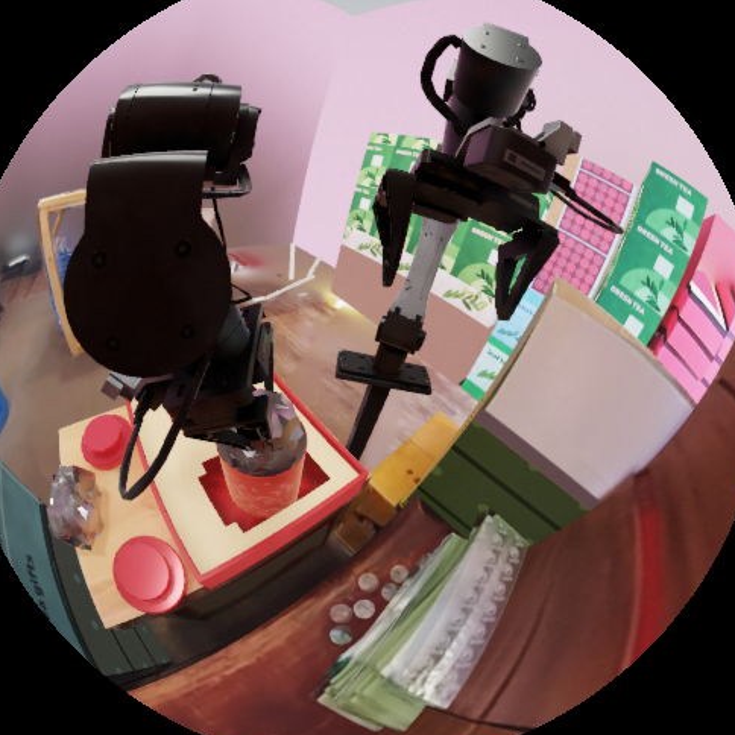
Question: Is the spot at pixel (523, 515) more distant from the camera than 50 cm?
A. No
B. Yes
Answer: A

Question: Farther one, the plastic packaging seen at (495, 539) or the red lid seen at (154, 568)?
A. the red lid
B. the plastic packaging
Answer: B

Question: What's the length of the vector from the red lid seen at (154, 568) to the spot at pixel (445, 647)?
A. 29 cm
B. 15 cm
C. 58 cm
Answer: A

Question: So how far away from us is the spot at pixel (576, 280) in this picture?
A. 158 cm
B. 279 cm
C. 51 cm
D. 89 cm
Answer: D

